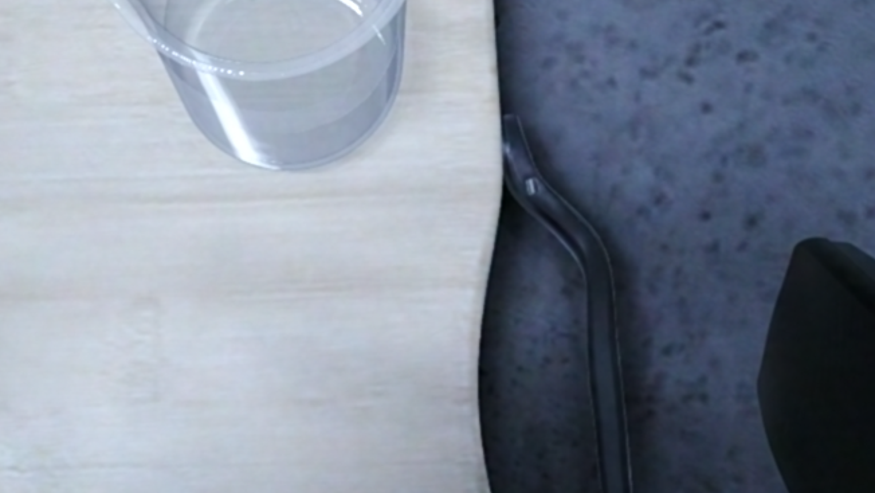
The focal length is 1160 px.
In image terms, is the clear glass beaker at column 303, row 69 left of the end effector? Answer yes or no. yes
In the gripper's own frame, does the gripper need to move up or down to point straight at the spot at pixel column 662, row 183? down
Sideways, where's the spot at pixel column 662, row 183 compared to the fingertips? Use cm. right: 6.1 cm
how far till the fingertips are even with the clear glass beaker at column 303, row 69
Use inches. 1.8 in
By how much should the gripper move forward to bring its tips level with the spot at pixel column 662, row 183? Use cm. 10.7 cm
